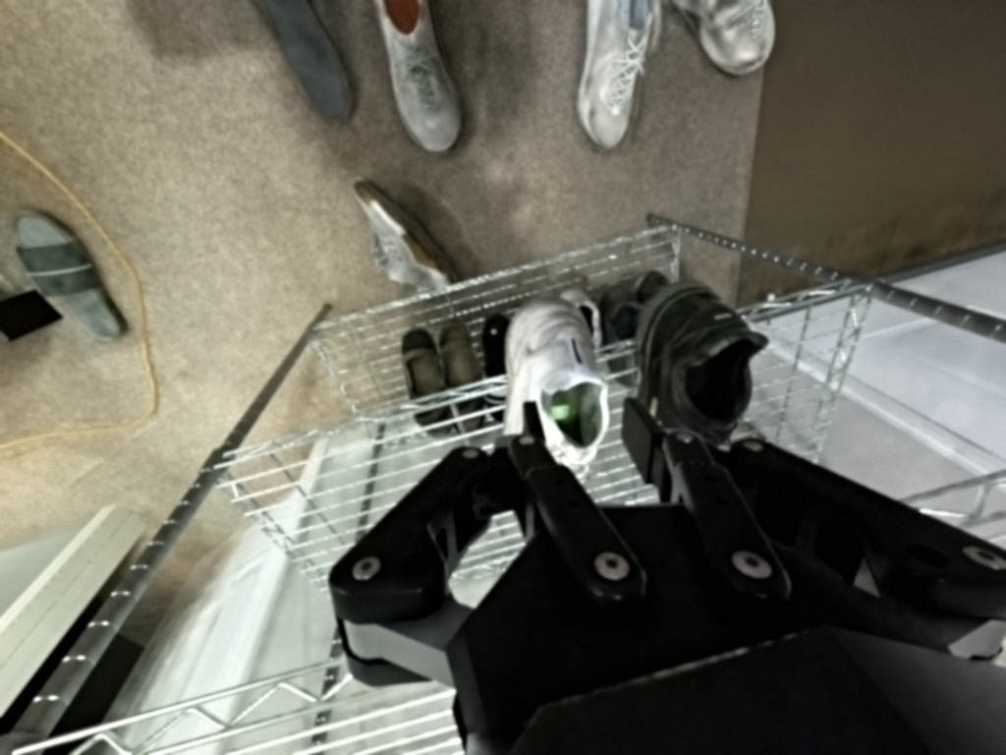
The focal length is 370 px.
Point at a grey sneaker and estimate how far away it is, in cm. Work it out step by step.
Pixel: (393, 243)
Edges: (372, 257), (417, 221)
Size in the image = √((417 - 372)² + (257 - 221)²) = 58 px
Real size ≈ 13.5 cm
Distance from the camera = focal length × real size / size in the image = 370 × 13.5 / 58 = 86.1 cm
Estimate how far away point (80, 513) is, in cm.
118.4
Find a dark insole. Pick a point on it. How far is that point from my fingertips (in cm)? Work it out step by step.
Where the fingertips would meet: at (579, 417), depth ≈ 16.9 cm
Dark insole: at (333, 97), depth ≈ 73.8 cm
Ahead = object depth - fingertip depth = 73.8 - 16.9 = 56.9 cm
Right of the fingertips ≈ -37.5 cm
Down from the fingertips ≈ -58.0 cm
Distance = √(ahead² + right² + down²) = √(56.9² + (-37.5)² + (-58.0)²) = 89.5 cm
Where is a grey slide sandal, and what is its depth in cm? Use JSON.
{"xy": [48, 257], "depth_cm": 76.3}
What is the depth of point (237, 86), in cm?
71.3
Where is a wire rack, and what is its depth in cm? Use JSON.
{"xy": [30, 731], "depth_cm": 25.4}
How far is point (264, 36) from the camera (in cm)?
68.4
